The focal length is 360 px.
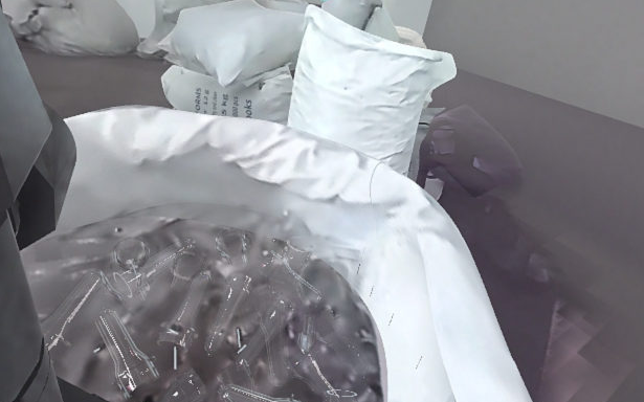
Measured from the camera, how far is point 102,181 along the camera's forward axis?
1.010 ft

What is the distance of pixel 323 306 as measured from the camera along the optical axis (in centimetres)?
34.4

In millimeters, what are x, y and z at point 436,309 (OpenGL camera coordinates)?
(66, -63, -208)

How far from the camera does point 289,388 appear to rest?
30.0cm

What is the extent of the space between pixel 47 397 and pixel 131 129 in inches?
8.42

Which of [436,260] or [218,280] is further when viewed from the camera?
[218,280]

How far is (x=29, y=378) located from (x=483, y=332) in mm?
195

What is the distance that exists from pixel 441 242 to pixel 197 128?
0.21 metres

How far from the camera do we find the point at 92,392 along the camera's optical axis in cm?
25.6

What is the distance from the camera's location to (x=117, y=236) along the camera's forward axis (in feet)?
1.04

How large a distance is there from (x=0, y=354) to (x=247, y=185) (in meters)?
0.29

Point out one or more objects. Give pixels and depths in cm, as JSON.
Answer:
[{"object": "preform", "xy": [254, 350], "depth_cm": 30.1}]

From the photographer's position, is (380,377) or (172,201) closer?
(380,377)

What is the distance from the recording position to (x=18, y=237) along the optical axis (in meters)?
0.13

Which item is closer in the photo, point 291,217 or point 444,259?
point 444,259

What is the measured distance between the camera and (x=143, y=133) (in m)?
0.29

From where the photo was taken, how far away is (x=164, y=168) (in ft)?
1.11

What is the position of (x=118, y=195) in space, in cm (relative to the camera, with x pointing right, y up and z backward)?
(-18.8, 0.5, -33.5)
